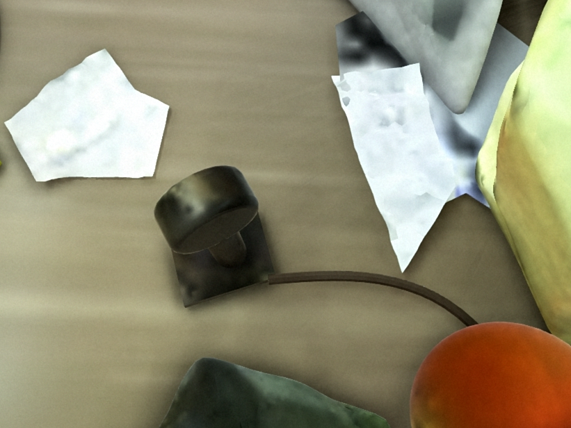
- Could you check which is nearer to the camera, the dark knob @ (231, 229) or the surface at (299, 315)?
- The dark knob @ (231, 229).
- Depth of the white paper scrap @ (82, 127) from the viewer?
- 272 millimetres.
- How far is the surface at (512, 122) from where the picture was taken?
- 161 millimetres.
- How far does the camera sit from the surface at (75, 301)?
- 247 millimetres.
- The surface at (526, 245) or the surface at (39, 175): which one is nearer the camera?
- The surface at (526, 245).
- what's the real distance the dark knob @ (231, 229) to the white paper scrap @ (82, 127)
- 122 millimetres.
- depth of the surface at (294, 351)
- 249 millimetres.
